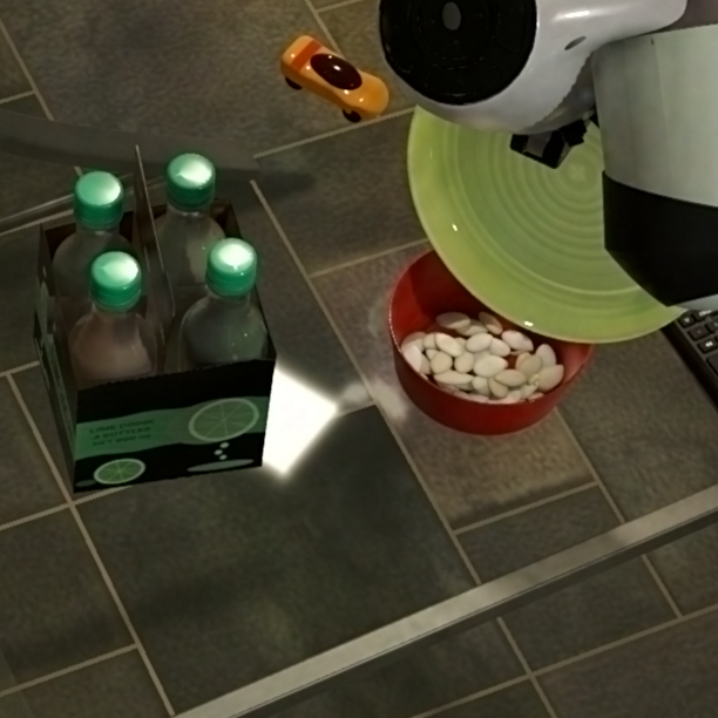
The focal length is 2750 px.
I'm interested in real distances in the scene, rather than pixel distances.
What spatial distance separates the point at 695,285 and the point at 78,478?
0.50 metres

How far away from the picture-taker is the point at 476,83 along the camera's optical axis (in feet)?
3.62

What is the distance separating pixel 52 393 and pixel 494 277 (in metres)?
0.26

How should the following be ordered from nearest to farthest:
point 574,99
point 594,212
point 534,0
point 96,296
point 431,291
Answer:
1. point 534,0
2. point 574,99
3. point 96,296
4. point 594,212
5. point 431,291

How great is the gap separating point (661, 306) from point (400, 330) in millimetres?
170

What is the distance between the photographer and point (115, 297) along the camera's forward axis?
4.644 ft

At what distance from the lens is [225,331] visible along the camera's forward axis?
1.46 m

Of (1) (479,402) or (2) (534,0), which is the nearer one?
(2) (534,0)

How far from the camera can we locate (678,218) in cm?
111.5

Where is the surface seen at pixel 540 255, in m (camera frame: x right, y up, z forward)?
(0.102, 0.058, 1.543)

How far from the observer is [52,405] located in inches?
61.42

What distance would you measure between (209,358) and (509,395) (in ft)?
0.69

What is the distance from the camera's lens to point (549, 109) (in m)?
1.16

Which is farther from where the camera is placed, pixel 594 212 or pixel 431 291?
pixel 431 291

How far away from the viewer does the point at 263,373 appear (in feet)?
4.85

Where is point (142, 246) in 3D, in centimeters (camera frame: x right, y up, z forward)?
(-11.7, 6.1, 149.0)

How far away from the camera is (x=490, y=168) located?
5.021 ft

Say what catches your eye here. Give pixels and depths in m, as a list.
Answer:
- small toy (325,72): 1.705 m
